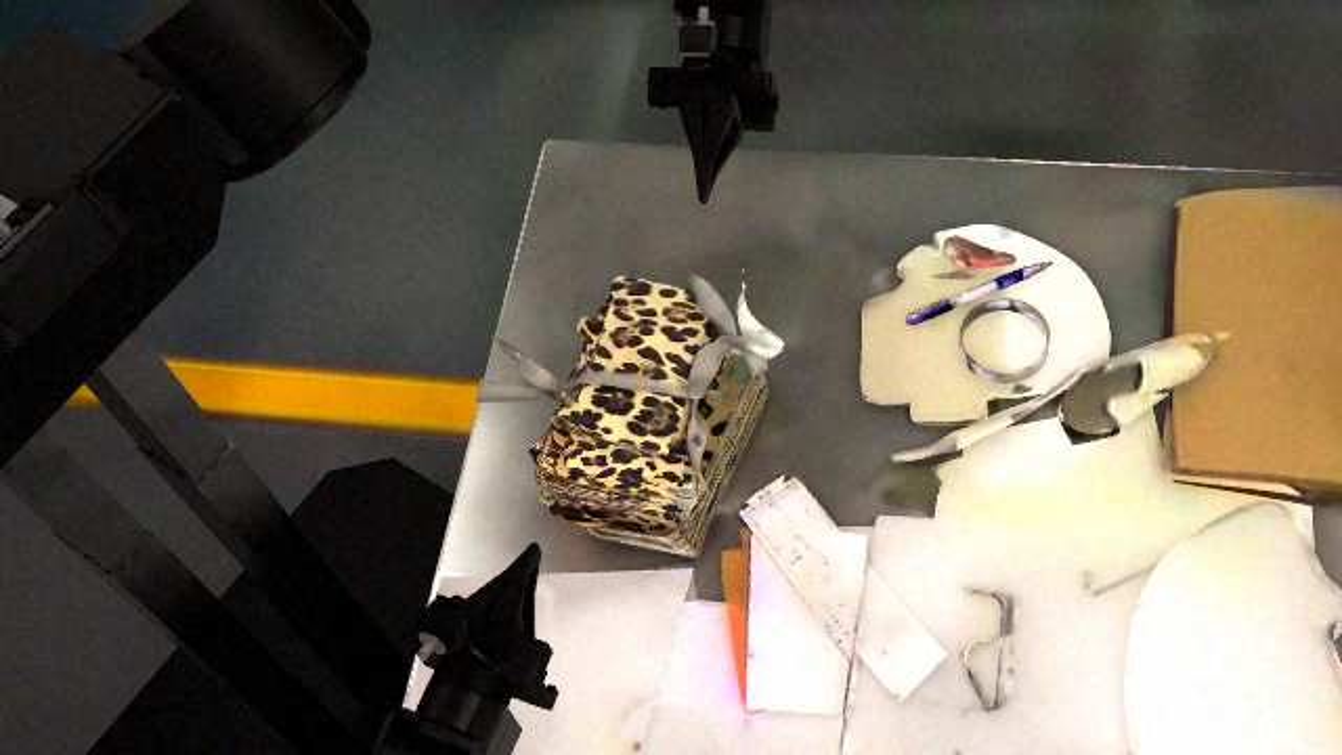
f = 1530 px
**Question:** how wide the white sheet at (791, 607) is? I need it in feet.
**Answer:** About 0.3 feet across.

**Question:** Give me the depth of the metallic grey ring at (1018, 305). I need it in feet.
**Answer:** About 4.6 feet from the camera.

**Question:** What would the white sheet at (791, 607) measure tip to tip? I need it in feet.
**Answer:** About 0.5 feet, I think.

